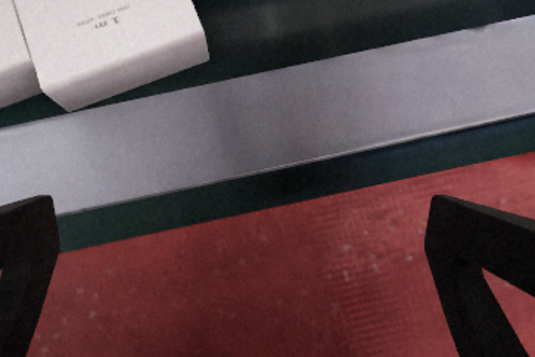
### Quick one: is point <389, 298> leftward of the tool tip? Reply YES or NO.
NO

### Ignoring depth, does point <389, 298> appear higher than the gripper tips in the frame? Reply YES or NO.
NO

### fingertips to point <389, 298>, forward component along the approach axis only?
44 mm

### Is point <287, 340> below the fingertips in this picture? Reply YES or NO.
YES

